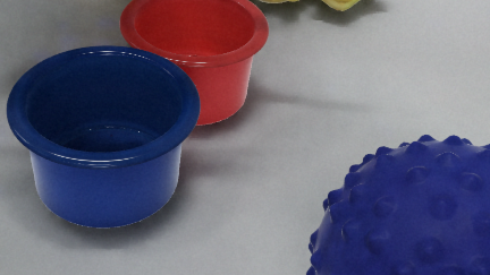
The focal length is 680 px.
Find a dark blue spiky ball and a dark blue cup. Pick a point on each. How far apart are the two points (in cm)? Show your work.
Dark blue spiky ball: pixel (457, 259), depth ≈ 18.0 cm
Dark blue cup: pixel (148, 106), depth ≈ 30.5 cm
Offset across the image ≈ 10.3 cm
Depth offset = 30.5 − 18.0 = 12.5 cm
Total distance = √(offset across the image² + depth offset²) = √(10.3² + 12.5²) = 16.2 cm
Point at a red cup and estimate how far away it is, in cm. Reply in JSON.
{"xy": [213, 36], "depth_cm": 35.8}
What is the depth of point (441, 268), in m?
0.180
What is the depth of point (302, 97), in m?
0.352
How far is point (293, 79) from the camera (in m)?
0.364
